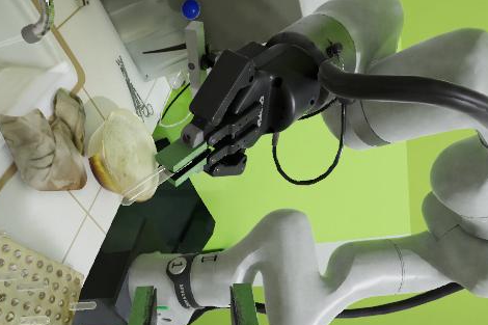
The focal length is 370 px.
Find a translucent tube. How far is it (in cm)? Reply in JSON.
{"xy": [129, 196], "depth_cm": 28.9}
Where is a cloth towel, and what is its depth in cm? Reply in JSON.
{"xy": [57, 153], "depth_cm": 63.0}
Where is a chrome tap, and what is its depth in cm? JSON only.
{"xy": [30, 31], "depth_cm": 42.2}
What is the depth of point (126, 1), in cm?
84.3
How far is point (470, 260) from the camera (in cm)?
61.6
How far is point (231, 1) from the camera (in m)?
0.804
